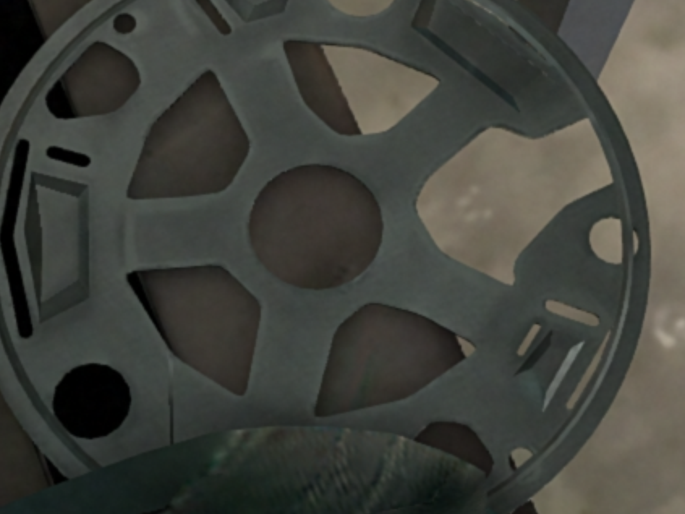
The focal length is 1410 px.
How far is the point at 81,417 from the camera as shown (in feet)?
0.700

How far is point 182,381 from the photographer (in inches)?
7.76

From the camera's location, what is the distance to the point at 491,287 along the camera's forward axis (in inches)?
8.03

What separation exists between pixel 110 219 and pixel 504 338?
0.059 metres

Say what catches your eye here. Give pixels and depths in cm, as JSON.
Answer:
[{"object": "grey round plate", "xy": [88, 316], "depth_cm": 20.0}]

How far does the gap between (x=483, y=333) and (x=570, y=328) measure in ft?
0.042

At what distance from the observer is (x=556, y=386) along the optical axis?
0.199 meters

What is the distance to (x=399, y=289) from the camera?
0.667ft

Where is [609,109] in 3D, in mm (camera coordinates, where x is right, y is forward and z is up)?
(41, 215, 23)

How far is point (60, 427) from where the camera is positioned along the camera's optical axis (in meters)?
0.194

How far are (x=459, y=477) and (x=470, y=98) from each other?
6.1 centimetres

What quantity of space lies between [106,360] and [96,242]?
0.058ft

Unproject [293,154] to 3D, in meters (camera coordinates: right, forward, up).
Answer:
(-0.007, 0.210, 0.015)

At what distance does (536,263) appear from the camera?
0.206m

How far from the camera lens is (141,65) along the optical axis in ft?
0.700
